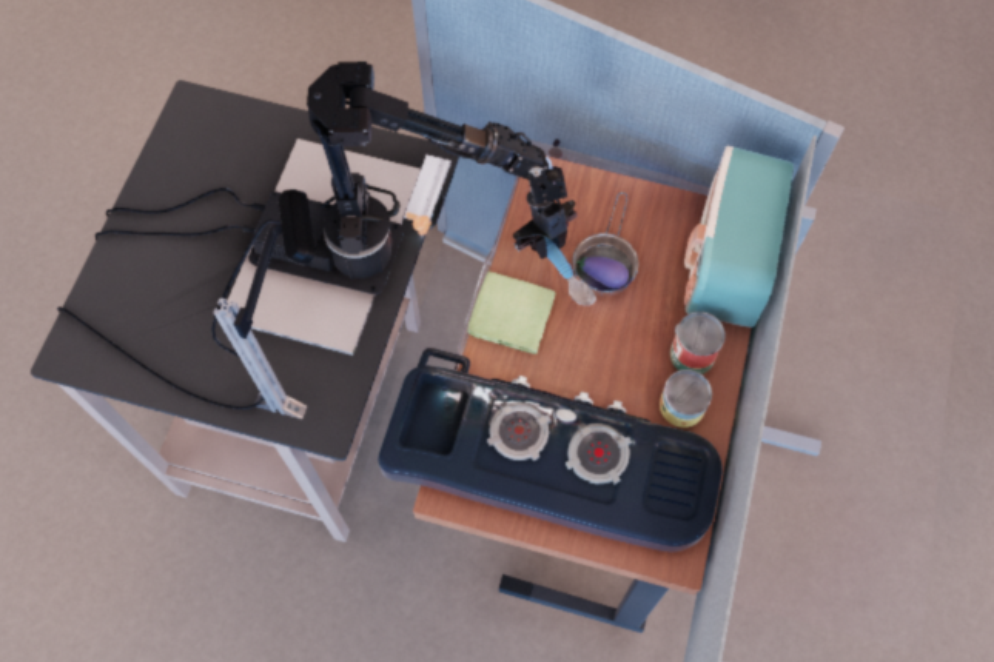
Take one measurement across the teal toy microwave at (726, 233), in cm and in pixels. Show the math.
Real span ≈ 12.3 cm
Endpoints: (695, 226), (781, 247)
Apparent span = √((781 − 695)² + (247 − 226)²) = 89 px
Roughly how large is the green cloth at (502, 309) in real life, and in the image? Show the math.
Real span ≈ 10.6 cm
Endpoints: (476, 301), (545, 323)
Apparent span = √((545 − 476)² + (323 − 301)²) = 72 px
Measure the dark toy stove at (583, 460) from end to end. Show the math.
Real span ≈ 44.9 cm
Endpoints: (394, 409), (717, 496)
Apparent span = √((717 − 394)² + (496 − 409)²) = 335 px
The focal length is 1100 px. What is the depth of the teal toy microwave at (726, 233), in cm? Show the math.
Distance from the camera = focal length × real span / apparent span = 1100 × 12.3 / 89 = 152.0 cm
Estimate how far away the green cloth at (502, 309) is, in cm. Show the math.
Distance from the camera = focal length × real span / apparent span = 1100 × 10.6 / 72 = 161.9 cm
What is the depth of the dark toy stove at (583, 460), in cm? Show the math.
Distance from the camera = focal length × real span / apparent span = 1100 × 44.9 / 335 = 147.4 cm
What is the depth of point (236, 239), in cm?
165.5
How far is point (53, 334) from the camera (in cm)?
157.9
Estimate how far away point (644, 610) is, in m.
1.89
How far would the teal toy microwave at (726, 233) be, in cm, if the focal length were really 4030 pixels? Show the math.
Distance from the camera = focal length × real span / apparent span = 4030 × 12.3 / 89 = 557.0 cm
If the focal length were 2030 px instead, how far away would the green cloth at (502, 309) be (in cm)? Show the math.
Distance from the camera = focal length × real span / apparent span = 2030 × 10.6 / 72 = 298.9 cm
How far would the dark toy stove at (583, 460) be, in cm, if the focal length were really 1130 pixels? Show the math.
Distance from the camera = focal length × real span / apparent span = 1130 × 44.9 / 335 = 151.5 cm
